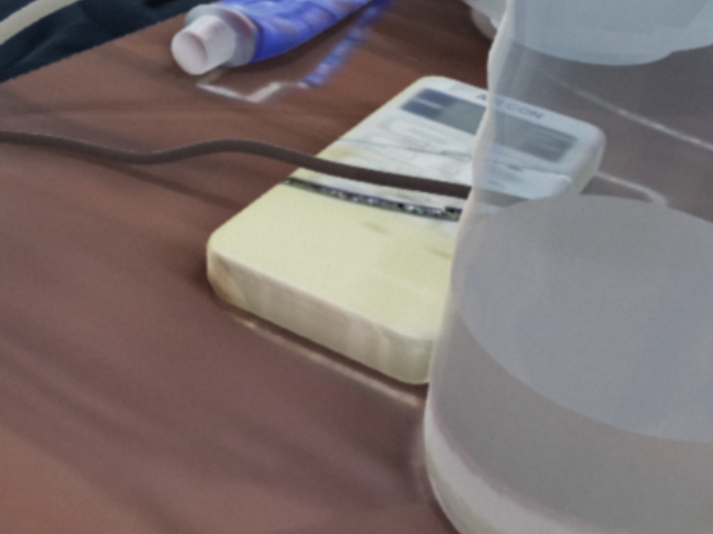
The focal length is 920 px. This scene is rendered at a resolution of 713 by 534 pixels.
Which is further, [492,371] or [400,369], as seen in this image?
[400,369]

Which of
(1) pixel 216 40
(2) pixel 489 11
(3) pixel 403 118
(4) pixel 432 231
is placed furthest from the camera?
(2) pixel 489 11

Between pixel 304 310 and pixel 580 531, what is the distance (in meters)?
0.073

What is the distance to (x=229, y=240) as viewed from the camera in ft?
0.640

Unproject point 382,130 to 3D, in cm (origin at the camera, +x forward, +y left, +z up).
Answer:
(24.0, -0.7, 3.6)

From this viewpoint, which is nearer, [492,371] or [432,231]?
[492,371]

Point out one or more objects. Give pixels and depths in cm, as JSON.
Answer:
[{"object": "off-white cable", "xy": [51, 5], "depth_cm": 23.6}, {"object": "blue ointment tube", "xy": [281, 17], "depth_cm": 30.0}]

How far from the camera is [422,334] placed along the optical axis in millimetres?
176

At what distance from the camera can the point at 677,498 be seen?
12.8cm

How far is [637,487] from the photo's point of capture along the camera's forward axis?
128 mm

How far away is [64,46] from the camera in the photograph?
325 millimetres

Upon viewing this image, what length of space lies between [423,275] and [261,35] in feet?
0.425

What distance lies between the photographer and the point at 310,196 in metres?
0.212

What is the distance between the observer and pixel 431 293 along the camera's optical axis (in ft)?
0.611

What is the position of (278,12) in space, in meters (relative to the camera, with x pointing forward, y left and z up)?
(0.303, 0.026, 0.084)

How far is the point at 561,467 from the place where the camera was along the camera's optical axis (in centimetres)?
13.0
